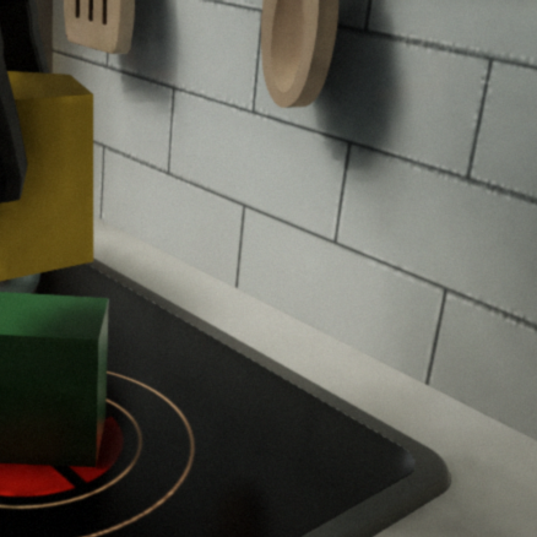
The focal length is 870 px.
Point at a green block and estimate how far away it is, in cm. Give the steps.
Position in the image: (20, 411)
Opposite edges: (24, 464), (31, 294)
Size in the image = sqrt((31 - 24)^2 + (464 - 294)^2) = 170 px
Actual size: about 4.6 cm
Distance from the camera = focal length * actual size / size in the image = 870 * 4.6 / 170 = 23.5 cm
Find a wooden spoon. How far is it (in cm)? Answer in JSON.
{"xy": [283, 26], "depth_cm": 29.1}
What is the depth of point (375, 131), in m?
0.296
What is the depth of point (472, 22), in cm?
26.0
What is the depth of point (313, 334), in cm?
33.2
